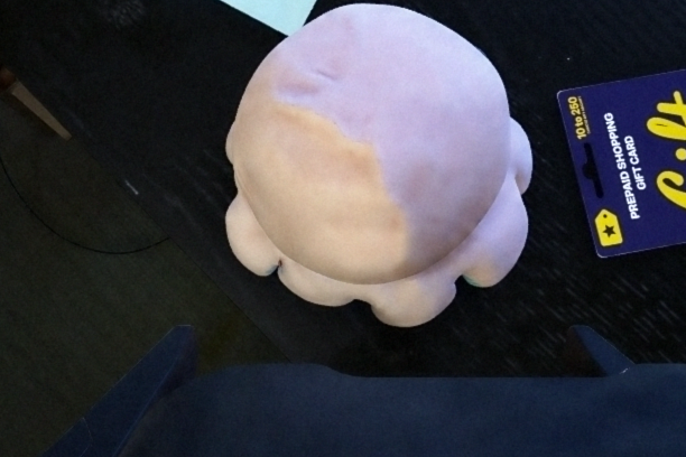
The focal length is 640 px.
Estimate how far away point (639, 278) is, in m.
0.33
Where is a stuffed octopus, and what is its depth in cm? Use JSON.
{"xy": [429, 148], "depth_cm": 21.8}
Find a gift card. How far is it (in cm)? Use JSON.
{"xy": [671, 164], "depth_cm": 34.1}
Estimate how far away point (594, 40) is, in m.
0.36
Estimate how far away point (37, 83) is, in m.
0.35
